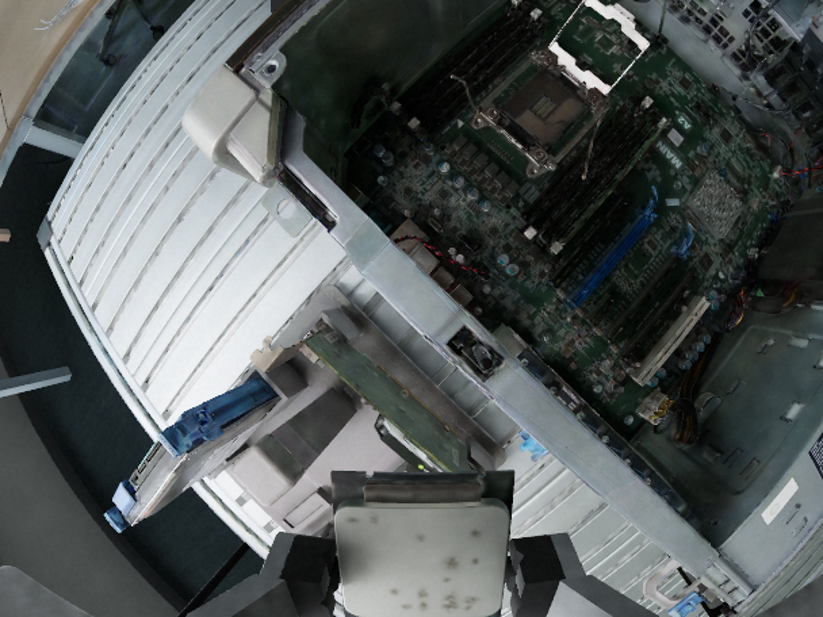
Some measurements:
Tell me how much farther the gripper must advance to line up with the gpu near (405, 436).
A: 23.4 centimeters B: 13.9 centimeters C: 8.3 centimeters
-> B
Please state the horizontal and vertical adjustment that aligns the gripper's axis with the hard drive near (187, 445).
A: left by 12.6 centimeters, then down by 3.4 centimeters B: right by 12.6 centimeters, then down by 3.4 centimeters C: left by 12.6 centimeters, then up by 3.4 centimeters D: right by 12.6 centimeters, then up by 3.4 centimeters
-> A
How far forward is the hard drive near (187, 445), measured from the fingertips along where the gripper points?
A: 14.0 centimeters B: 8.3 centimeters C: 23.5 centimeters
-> B
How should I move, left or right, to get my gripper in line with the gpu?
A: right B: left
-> B
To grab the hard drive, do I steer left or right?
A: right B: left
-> B
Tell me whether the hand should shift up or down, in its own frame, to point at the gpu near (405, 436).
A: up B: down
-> B
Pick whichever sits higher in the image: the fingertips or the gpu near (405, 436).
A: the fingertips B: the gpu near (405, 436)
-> B
